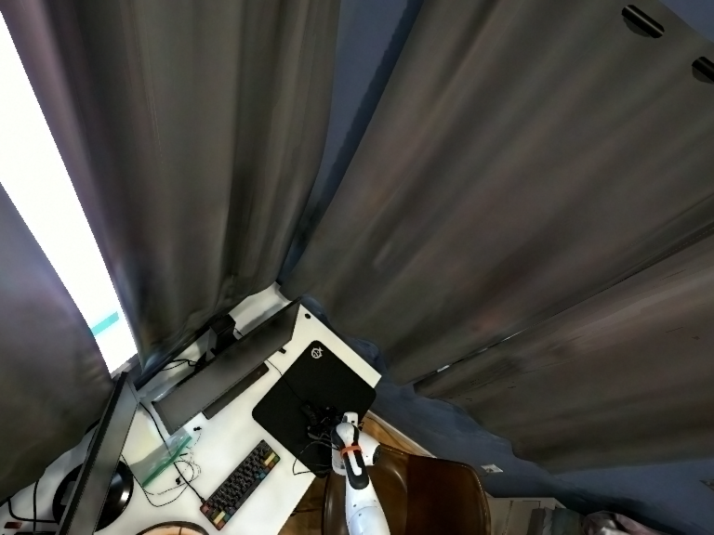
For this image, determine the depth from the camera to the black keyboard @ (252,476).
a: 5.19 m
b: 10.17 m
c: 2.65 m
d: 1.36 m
d
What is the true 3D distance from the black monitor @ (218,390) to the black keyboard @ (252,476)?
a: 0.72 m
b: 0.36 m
b
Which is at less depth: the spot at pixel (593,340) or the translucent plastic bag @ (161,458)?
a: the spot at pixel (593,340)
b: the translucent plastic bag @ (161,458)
a
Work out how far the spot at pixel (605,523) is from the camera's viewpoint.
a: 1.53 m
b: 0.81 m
a
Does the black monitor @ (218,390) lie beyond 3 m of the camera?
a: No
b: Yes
a
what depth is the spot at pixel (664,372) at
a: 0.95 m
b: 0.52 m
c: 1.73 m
a
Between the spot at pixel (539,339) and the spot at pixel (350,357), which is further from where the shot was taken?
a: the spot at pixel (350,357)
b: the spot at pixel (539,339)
a
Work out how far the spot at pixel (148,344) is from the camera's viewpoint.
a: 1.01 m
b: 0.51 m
a
